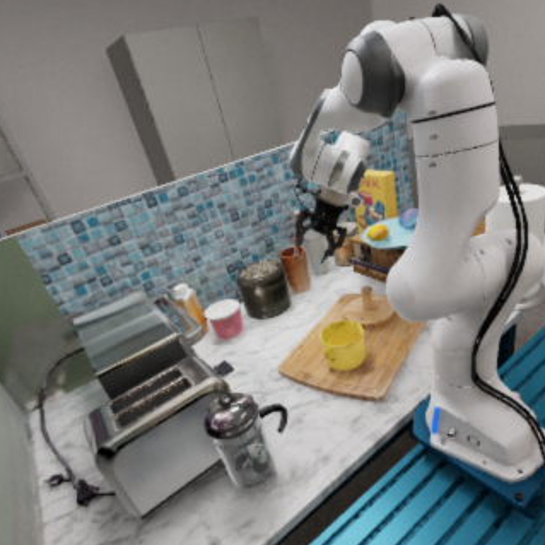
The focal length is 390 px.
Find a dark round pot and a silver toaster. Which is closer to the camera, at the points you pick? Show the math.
Dark round pot: at (258, 303), depth ≈ 126.1 cm
Silver toaster: at (137, 433), depth ≈ 68.9 cm
Depths: 68.9 < 126.1
Closer to the camera: silver toaster
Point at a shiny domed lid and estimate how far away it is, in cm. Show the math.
Position in the image: (231, 421)
Opposite edges: (210, 436), (251, 395)
Apparent size = √((251 − 210)² + (436 − 395)²) = 58 px
Actual size ≈ 9.8 cm
Depth = focal length × actual size ÷ apparent size = 390 × 9.8 ÷ 58 = 65.9 cm
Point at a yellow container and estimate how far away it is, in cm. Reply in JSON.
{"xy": [349, 337], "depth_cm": 103.0}
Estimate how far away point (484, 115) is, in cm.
49.7
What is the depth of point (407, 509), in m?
0.727
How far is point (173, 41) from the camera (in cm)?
233.3
